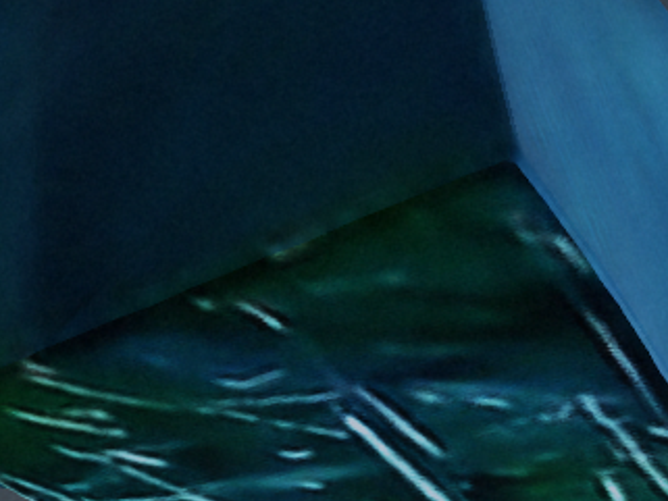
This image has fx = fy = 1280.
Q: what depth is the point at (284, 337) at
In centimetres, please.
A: 14.4 cm
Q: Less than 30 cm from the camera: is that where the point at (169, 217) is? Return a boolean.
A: true
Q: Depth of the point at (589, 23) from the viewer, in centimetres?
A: 17.7 cm
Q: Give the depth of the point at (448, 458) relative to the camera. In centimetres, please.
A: 16.6 cm
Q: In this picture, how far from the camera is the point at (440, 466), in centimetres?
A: 16.7 cm
